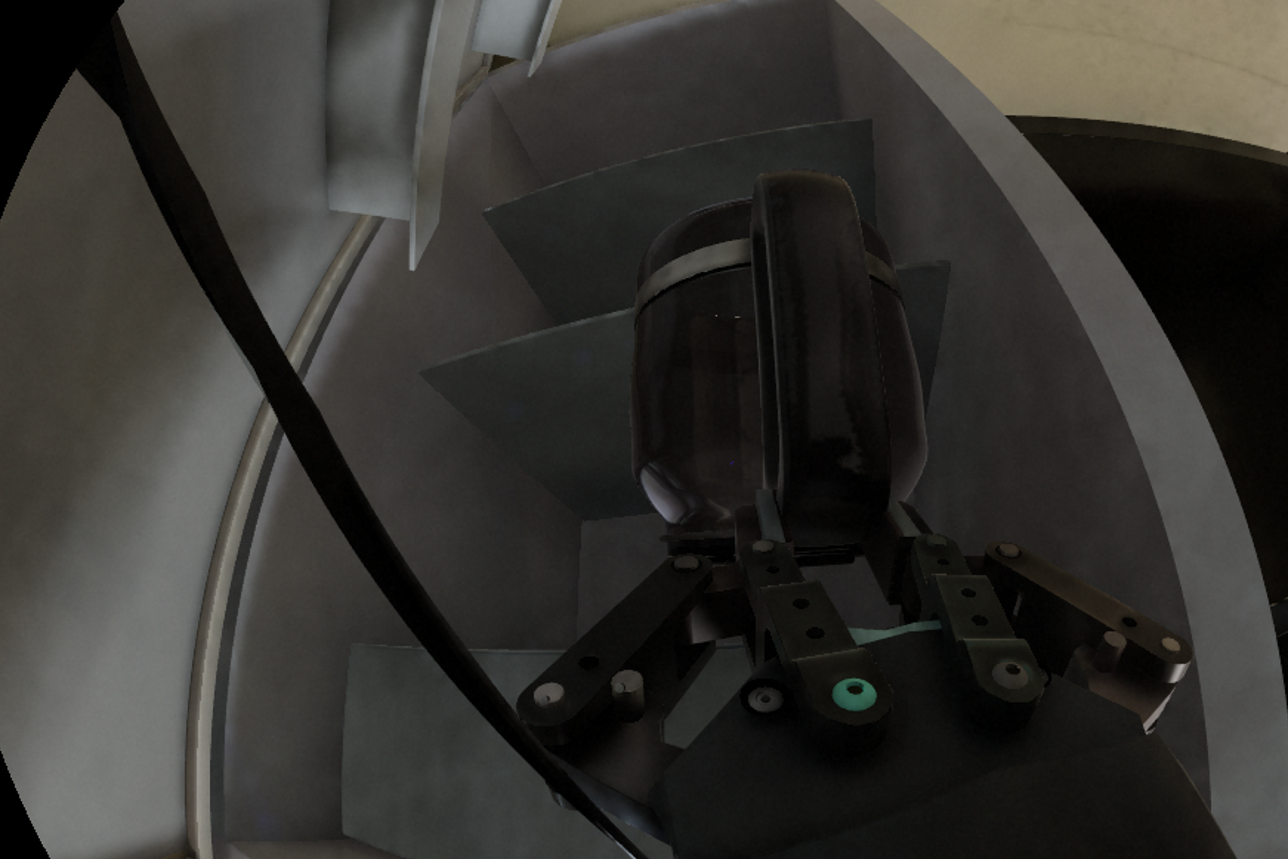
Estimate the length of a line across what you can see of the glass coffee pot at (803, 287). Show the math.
Physical span: about 12.8 cm
Opposite edges: (630, 376), (916, 362)
Span in the image = sqrt((916 - 630)^2 + (376 - 362)^2) = 286 px
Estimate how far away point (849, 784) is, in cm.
6.4
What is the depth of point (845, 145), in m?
0.42
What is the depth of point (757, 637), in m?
0.11
